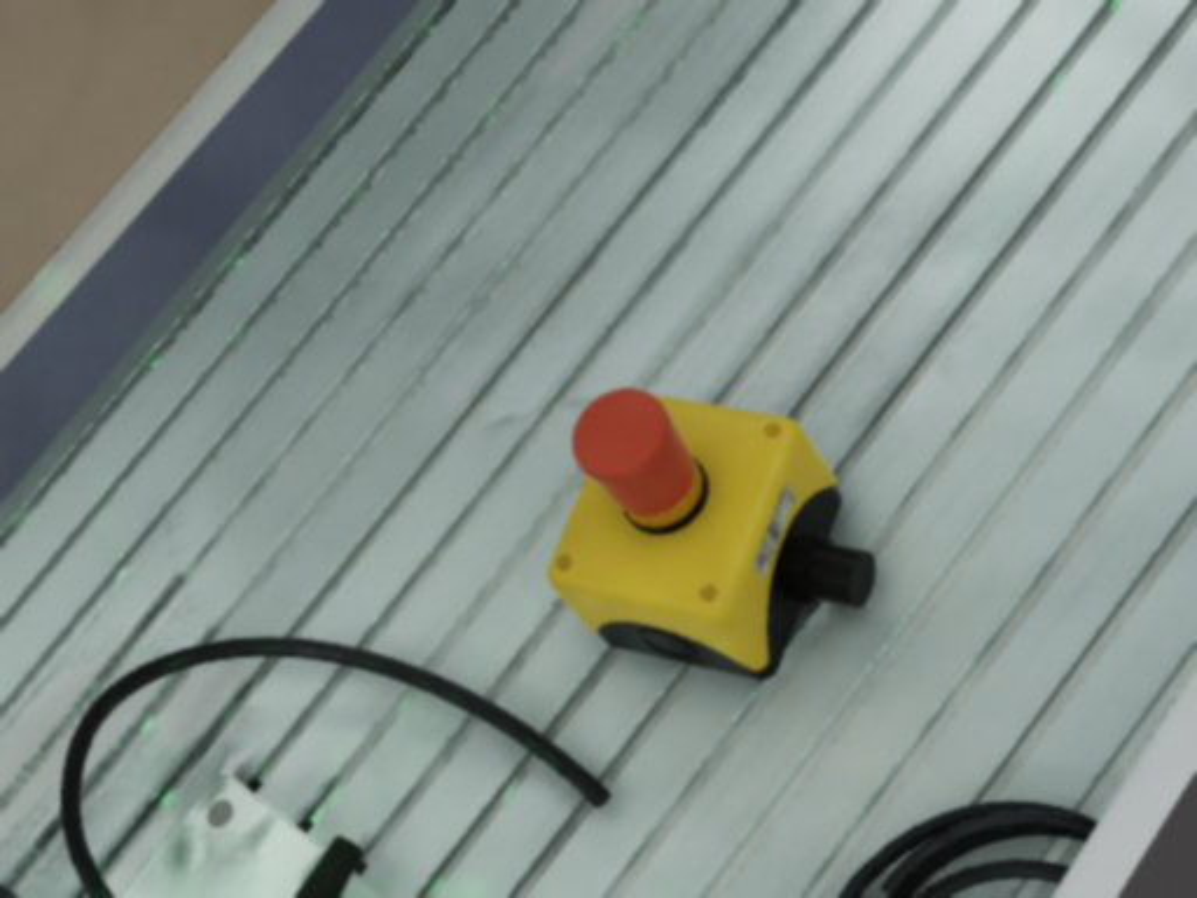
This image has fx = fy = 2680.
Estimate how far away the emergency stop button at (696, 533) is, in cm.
91.1
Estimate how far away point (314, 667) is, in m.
1.005
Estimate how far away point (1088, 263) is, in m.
0.966
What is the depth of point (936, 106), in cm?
102.1
